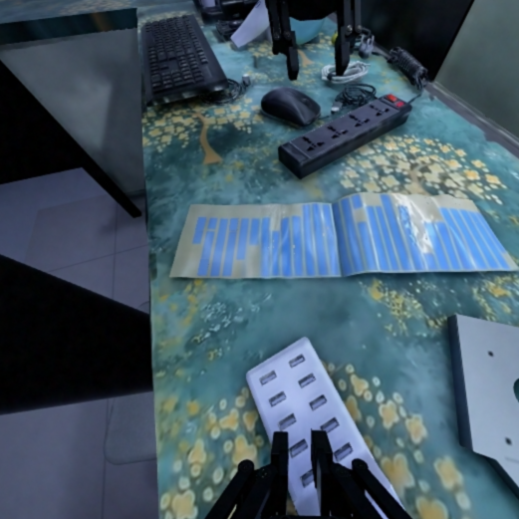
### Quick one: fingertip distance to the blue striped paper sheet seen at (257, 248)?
My estimate: 17 cm.

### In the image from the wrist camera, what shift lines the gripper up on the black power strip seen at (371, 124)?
Move 12 cm right and 33 cm up.

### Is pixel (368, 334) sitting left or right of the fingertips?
Right, that's it.

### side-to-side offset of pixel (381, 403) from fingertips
It's 7 cm right.

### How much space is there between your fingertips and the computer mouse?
That's about 42 cm.

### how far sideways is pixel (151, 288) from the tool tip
15 cm left to line up with pixel (151, 288).

